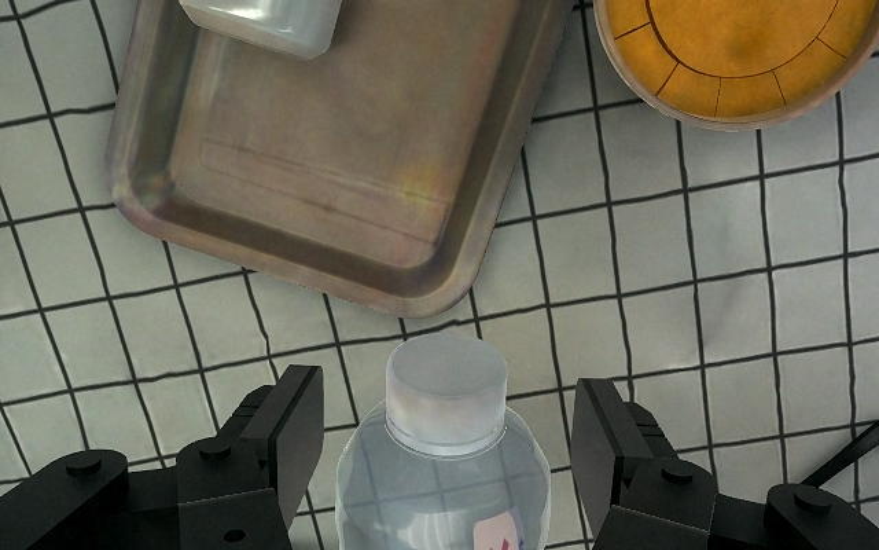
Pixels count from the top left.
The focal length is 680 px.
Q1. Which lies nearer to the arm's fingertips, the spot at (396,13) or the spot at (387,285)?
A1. The spot at (387,285)

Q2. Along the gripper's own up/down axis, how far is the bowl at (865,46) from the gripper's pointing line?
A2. 8.8 cm up

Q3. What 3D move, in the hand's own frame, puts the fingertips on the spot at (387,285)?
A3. 3.4 cm to the left, 2.1 cm down, 18.7 cm forward

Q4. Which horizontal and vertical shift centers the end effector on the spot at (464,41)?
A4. 0.3 cm to the right, 9.4 cm up

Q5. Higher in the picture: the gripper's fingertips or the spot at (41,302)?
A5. The spot at (41,302)

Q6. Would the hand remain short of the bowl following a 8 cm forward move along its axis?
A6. Yes

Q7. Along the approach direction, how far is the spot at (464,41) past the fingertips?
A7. 19.6 cm

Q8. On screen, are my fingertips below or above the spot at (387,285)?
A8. Below

